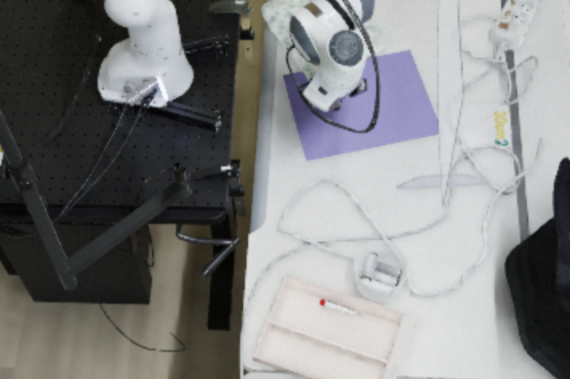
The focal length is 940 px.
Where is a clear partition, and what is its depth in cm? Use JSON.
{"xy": [445, 40], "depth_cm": 207.6}
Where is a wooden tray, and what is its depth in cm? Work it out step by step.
Position in the image: (284, 344)
Edge pixels: (269, 317), (401, 362)
Size in pixels = √((401 − 269)² + (362 − 317)²) = 139 px
Actual size ≈ 28.8 cm
Distance from the camera = focal length × actual size ÷ size in pixels = 940 × 28.8 ÷ 139 = 194.8 cm
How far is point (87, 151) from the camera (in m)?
2.15
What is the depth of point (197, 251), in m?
2.89
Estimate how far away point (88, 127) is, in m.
2.19
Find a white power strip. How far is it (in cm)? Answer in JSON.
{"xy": [511, 37], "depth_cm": 225.7}
